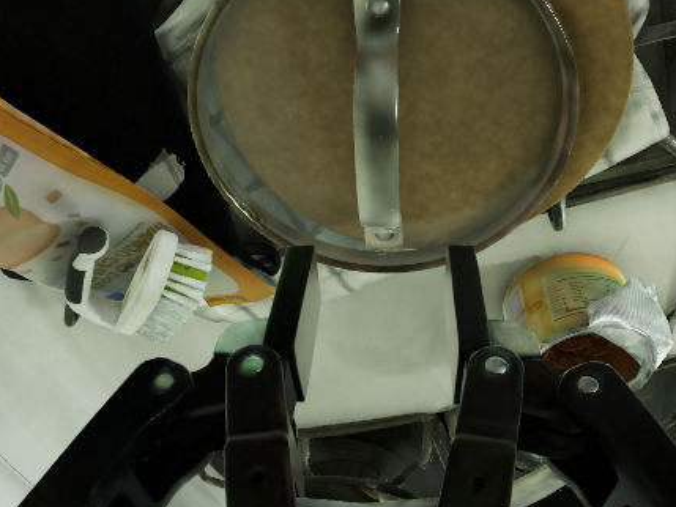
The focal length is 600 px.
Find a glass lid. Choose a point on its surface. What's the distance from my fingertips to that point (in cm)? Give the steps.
Where the fingertips would meet: pixel (379, 269), depth ≈ 16.3 cm
Glass lid: pixel (312, 79), depth ≈ 22.9 cm
Ahead = object depth - fingertip depth = 22.9 - 16.3 = 6.6 cm
Right of the fingertips ≈ -2.8 cm
Down from the fingertips ≈ -6.4 cm
Straight-line distance = sqrt(ahead^2 + right^2 + down^2) = sqrt(6.6^2 + (-2.8)^2 + (-6.4)^2) = 9.6 cm
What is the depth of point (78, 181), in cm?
24.1
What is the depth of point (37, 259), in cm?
27.4
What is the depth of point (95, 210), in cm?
25.5
